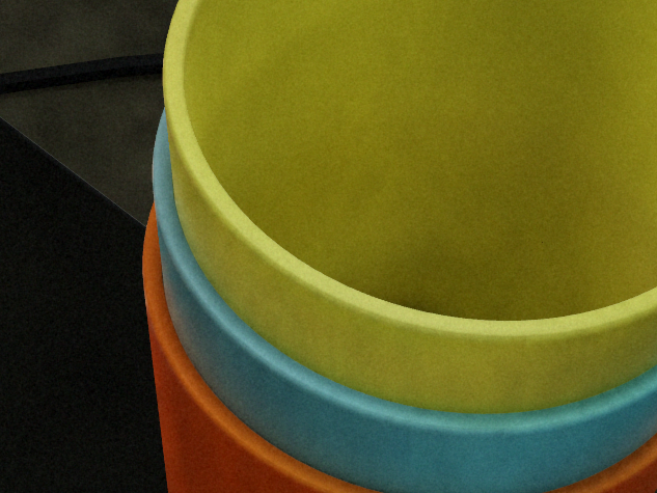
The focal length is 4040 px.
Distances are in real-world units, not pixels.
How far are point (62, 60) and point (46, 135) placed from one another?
0.04 meters

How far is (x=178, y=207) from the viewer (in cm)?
51.0

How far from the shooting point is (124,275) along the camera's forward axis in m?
0.64

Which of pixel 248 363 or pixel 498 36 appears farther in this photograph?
pixel 498 36

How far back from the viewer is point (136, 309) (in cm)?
63.2

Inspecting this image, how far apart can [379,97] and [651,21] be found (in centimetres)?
4.2

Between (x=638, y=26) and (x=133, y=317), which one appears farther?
(x=133, y=317)

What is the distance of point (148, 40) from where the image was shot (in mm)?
1640

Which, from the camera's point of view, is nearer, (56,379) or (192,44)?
(192,44)

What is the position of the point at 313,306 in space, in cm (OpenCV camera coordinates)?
(-0.2, 0.7, 48.6)

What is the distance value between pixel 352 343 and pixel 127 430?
0.442 feet

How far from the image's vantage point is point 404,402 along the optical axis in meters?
0.50

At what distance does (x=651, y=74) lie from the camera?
53.6 centimetres

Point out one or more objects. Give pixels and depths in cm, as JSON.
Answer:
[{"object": "blue cup", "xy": [494, 442], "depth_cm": 49.8}]

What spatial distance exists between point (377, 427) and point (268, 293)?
0.02 metres

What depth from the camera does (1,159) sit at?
2.126 ft

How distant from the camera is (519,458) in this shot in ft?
1.65

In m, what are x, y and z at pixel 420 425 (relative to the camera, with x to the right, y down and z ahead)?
(0.011, 0.022, 0.495)
